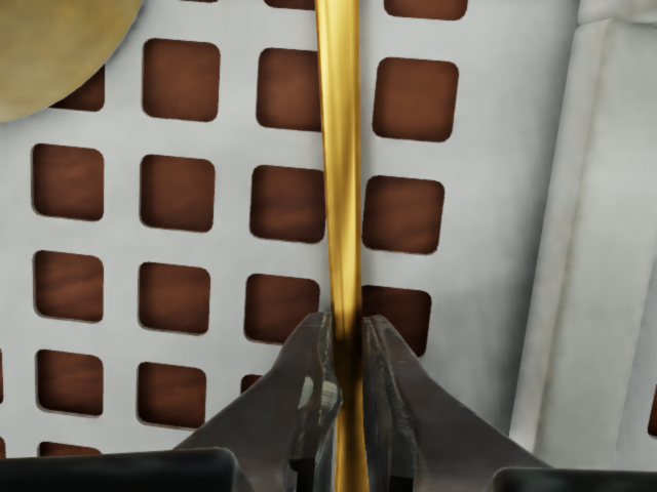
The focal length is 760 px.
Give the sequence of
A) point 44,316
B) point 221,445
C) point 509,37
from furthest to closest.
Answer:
point 44,316 → point 509,37 → point 221,445

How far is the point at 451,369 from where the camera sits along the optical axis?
0.15 meters

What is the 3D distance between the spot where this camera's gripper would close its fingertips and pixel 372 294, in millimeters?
15

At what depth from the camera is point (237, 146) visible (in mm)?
147

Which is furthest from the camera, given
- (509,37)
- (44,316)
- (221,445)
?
(44,316)

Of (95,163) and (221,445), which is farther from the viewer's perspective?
(95,163)

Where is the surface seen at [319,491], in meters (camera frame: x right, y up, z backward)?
(-0.001, -0.029, -0.091)

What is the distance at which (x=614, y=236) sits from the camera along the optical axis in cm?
11.8

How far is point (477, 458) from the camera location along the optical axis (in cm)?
8.1

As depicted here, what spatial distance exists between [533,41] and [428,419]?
77mm

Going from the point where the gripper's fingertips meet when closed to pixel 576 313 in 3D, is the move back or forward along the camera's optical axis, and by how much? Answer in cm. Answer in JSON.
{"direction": "back", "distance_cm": 2.0}

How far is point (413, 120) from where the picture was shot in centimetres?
14.6

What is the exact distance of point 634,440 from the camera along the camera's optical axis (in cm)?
15.3

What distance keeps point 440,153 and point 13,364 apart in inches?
3.93

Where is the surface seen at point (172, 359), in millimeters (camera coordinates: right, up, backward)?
(-32, -24, -159)

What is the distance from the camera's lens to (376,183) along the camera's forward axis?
0.15 meters

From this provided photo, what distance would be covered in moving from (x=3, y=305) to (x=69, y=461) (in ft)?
0.45

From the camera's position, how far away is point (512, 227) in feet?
0.48

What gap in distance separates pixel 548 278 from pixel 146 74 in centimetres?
8.5

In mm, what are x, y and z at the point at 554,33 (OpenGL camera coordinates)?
(40, 38, -136)

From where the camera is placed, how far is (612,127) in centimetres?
11.5

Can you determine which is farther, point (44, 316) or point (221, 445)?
point (44, 316)

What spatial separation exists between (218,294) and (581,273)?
0.07 m

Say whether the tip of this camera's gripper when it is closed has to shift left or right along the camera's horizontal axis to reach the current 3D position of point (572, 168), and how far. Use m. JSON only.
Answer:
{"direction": "right", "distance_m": 0.037}

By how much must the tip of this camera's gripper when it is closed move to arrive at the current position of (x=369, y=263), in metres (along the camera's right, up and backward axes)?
(0.005, 0.007, -0.007)

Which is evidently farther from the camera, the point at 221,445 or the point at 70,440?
the point at 70,440
